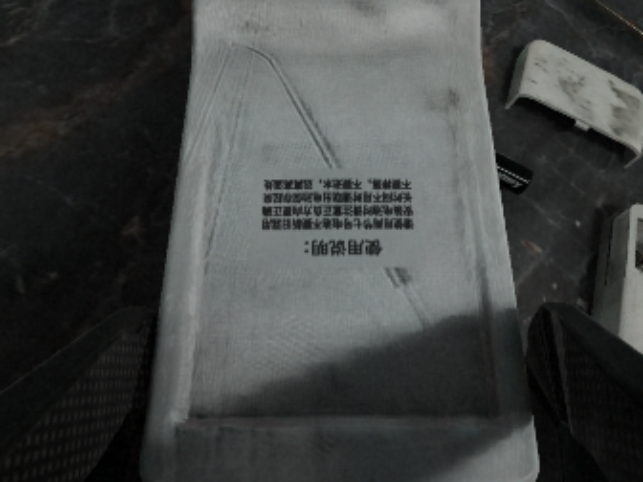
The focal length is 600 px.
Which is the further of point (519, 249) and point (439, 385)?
point (519, 249)

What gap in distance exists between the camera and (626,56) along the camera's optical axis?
0.268 metres

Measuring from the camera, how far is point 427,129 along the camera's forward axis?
0.328 ft

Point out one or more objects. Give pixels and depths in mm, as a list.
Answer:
- white remote control (402, 366): 82 mm

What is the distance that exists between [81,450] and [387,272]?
0.047m

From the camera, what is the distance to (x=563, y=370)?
0.073m

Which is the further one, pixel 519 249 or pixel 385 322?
pixel 519 249

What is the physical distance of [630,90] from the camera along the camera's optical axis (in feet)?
0.787

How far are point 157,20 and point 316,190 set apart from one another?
13.6 cm

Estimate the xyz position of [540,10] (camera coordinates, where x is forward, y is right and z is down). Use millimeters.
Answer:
(265, 97, -102)

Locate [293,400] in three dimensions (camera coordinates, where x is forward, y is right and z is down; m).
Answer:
(0.081, -0.004, 0.022)

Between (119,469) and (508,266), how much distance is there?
6.1 centimetres

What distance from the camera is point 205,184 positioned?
0.316 feet

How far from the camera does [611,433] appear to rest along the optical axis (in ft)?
0.193

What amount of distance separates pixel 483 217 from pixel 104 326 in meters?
0.057

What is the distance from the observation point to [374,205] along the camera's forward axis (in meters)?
0.093

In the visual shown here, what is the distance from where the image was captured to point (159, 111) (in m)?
0.185

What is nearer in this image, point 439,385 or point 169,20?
point 439,385
